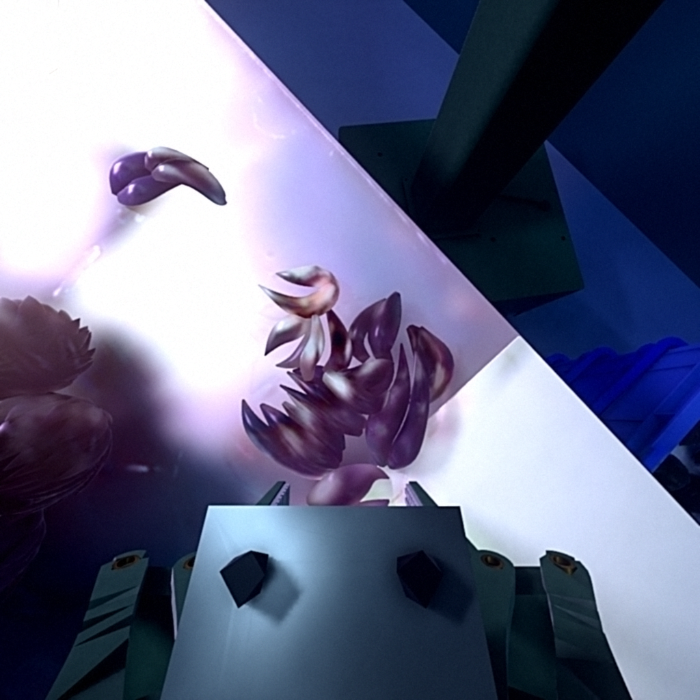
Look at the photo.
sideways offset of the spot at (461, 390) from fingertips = Right by 3.0 in
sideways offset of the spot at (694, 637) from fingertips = Right by 8.4 in
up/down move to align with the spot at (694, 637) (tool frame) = Down by 3.4 in
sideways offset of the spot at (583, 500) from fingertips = Right by 6.0 in
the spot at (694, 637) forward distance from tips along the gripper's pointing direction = 0.7 in
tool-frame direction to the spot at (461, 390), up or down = Up
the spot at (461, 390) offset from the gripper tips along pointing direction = 0.4 in
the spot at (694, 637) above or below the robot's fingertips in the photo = Below
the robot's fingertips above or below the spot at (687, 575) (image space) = Above
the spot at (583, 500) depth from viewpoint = 6.5 in
